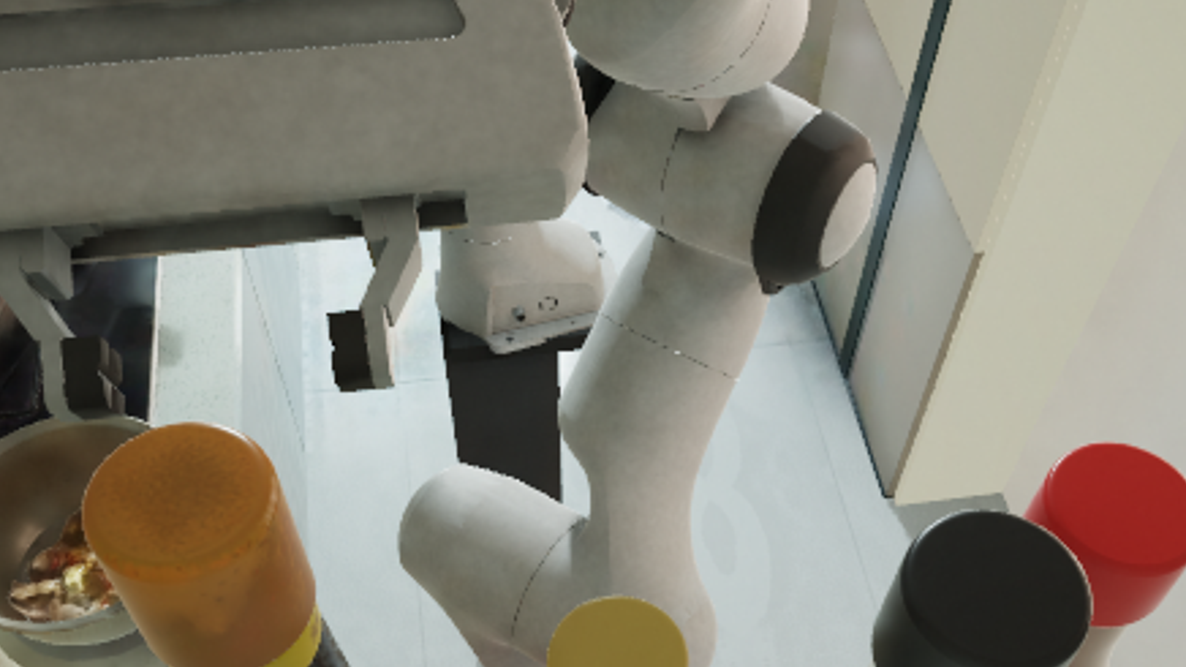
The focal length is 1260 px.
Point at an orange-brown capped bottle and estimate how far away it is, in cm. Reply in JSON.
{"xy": [167, 521], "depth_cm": 20.5}
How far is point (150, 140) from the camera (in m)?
0.314
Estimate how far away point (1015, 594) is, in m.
0.188
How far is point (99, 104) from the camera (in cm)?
31.5
